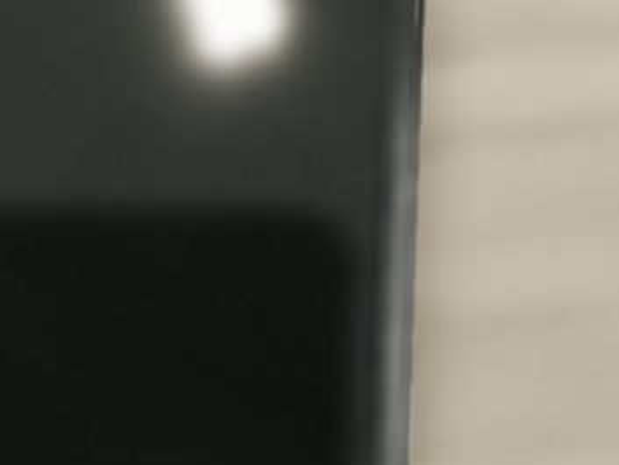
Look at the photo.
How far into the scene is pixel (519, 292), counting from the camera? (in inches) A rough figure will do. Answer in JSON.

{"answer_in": 5}

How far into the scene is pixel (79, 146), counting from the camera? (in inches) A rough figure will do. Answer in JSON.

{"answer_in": 4}

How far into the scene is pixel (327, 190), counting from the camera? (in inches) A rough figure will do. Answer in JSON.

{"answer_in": 4}

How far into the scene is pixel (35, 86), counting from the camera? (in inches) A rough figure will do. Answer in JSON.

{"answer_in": 4}

